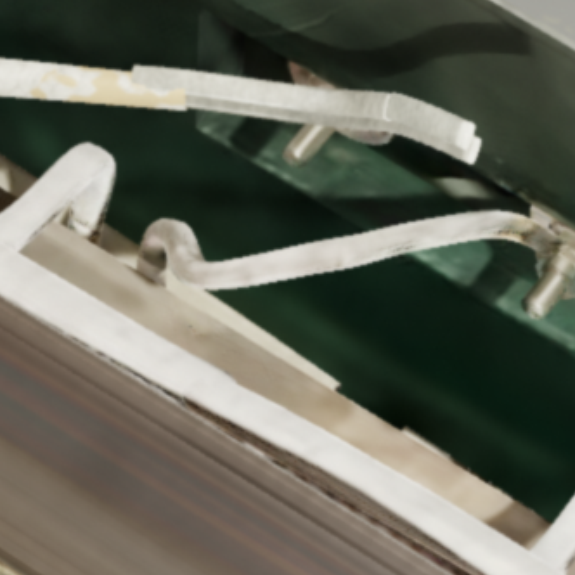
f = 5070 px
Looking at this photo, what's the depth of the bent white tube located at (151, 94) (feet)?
5.7 ft
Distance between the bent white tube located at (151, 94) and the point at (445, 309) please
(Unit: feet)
0.5 ft
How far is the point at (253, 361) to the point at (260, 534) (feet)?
0.3 ft
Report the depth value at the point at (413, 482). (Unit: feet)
5.6 ft
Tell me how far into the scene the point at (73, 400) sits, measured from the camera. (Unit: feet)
5.7 ft
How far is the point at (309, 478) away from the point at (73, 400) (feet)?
0.3 ft
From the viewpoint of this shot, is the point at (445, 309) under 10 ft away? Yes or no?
yes
